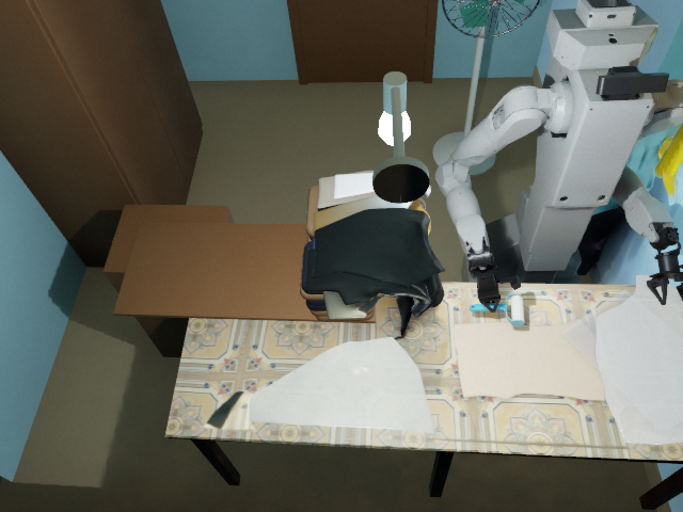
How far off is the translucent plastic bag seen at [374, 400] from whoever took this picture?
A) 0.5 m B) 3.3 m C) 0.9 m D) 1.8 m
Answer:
D) 1.8 m
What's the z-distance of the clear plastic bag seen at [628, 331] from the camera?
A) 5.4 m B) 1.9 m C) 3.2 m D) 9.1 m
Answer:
B) 1.9 m
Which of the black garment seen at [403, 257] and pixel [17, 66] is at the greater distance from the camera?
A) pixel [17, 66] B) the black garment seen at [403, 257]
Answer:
A) pixel [17, 66]
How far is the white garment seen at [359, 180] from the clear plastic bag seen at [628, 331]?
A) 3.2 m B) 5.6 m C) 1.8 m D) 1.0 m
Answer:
D) 1.0 m
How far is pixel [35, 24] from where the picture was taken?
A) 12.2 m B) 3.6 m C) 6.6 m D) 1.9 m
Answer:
D) 1.9 m
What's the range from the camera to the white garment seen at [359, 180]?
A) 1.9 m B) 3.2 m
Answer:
A) 1.9 m
